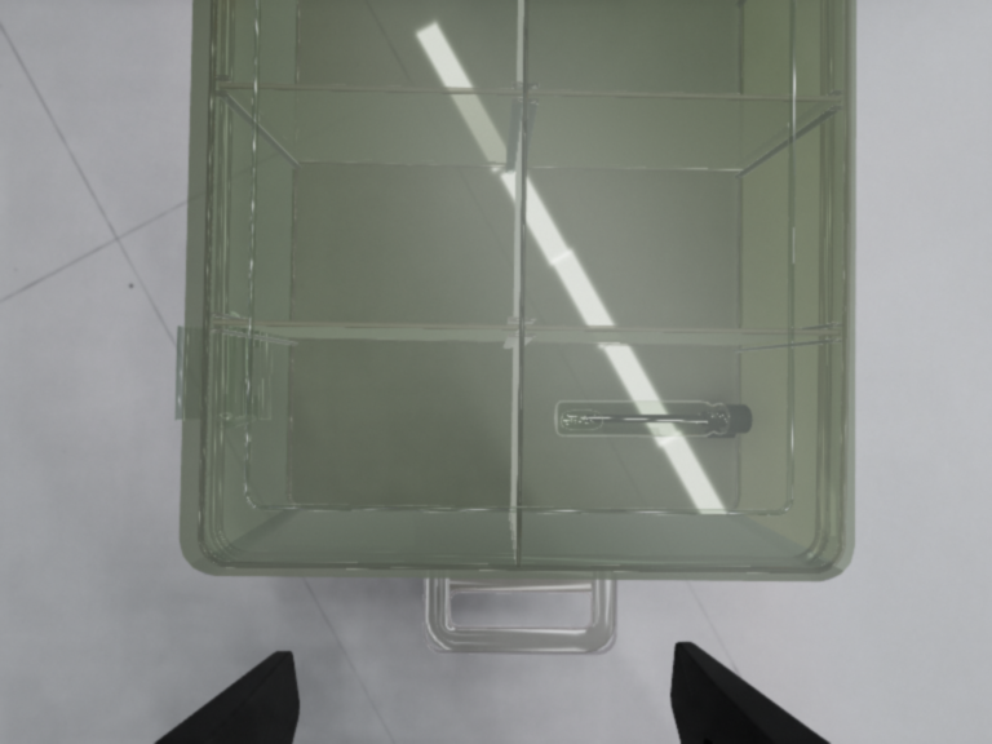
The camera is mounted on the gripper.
Query: Sideways adjustment for pixel (x=795, y=669)? Answer in centimeters. No need to be exact.
Result: 9 to the right
Query: Looking at the gripper, is pixel (x=41, y=350) off to its left or its right?
Result: left
Query: What's the left-right separation from the fingertips to pixel (x=981, y=636)? Answer in centimeters. No need to be exact.
Result: 14 to the right
